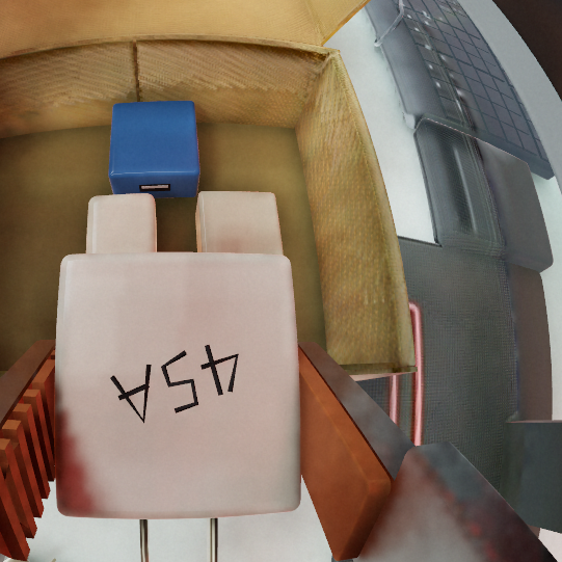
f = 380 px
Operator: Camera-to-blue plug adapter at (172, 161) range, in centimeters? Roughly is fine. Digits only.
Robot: 15
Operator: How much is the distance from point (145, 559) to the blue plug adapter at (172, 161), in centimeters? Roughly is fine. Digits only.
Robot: 14
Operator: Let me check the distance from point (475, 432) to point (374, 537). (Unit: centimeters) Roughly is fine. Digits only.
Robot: 16
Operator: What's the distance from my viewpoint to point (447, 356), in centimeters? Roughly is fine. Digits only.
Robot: 17
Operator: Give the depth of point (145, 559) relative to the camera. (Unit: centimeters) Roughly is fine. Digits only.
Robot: 5
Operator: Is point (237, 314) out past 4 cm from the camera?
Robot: yes
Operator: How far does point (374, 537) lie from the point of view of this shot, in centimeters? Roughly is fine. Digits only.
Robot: 4
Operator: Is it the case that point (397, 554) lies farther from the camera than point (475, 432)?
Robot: no
